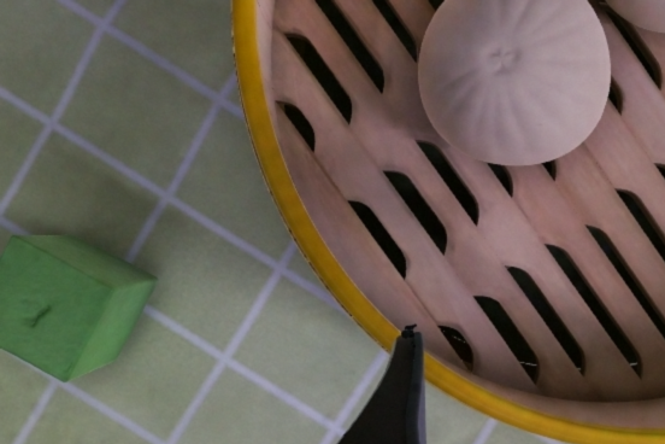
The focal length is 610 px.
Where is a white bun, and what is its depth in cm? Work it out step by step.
Pixel: (529, 107)
Endpoints: (418, 82), (610, 82)
Span in the image = 610 - 418 = 192 px
Physical span ≈ 5.0 cm
Distance = focal length * physical span / span in the image = 610 * 5.0 / 192 = 15.9 cm
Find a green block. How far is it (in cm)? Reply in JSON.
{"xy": [68, 327], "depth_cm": 18.4}
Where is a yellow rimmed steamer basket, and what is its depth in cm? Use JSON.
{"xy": [604, 396], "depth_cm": 19.3}
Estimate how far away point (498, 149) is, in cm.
16.2
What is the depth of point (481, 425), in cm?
22.1
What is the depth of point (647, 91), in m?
0.185
